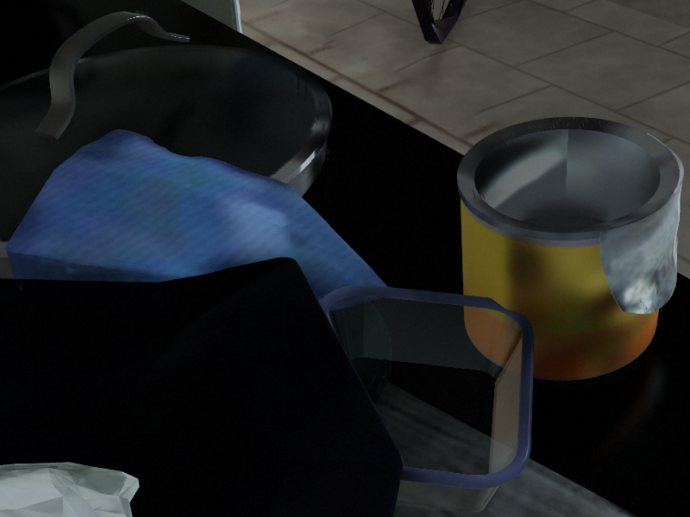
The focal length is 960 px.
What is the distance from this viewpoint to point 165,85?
0.51 meters

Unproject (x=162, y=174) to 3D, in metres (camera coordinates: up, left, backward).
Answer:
(0.037, 0.080, -0.423)

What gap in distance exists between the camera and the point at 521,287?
321 millimetres

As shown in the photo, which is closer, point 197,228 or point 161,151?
point 197,228

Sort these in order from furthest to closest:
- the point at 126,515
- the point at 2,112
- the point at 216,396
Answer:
1. the point at 2,112
2. the point at 216,396
3. the point at 126,515

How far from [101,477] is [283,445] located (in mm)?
51

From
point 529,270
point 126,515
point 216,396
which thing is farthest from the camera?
point 529,270

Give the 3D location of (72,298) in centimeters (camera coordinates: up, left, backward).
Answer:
(-1.6, 10.6, -37.4)

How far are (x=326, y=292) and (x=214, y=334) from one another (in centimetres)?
6.1

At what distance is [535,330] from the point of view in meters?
0.33

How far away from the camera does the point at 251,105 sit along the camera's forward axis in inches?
19.22

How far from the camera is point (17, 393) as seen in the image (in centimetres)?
34.8

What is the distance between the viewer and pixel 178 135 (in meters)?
0.46

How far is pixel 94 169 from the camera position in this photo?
0.42 m

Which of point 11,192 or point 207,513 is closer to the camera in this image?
point 207,513

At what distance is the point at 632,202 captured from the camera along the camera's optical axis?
0.36 m

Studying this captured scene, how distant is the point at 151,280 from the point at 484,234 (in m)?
0.14

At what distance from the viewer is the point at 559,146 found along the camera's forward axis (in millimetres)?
366

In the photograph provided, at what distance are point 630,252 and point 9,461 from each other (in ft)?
0.71

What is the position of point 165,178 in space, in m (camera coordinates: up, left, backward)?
(0.035, 0.078, -0.420)

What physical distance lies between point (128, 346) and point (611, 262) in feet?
0.58

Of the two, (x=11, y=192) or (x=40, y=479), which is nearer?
(x=40, y=479)

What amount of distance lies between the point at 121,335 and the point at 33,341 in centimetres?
3.5
